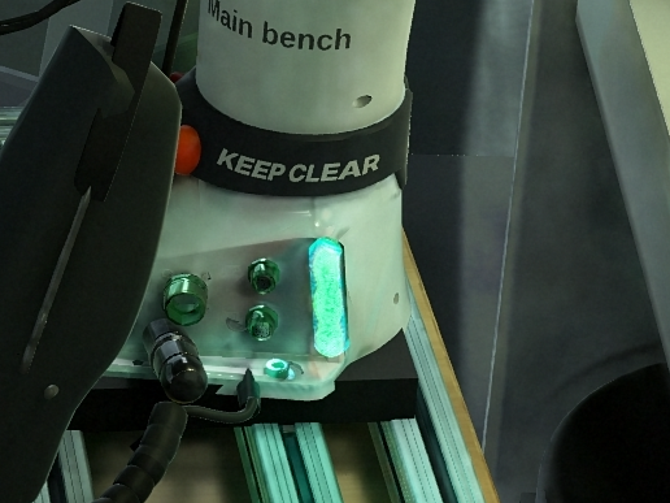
### Where along the depth axis is the point at <404, 142>, counting from the camera, in m?
Close to 1.80 m.

### So how far away from us is the point at <291, 50> in this picture, in m?
1.73 m or so.

### Measure the straight-line distance from the point at <157, 245> to the point at <291, 50>. I need it in m.
Best guess: 0.16 m.

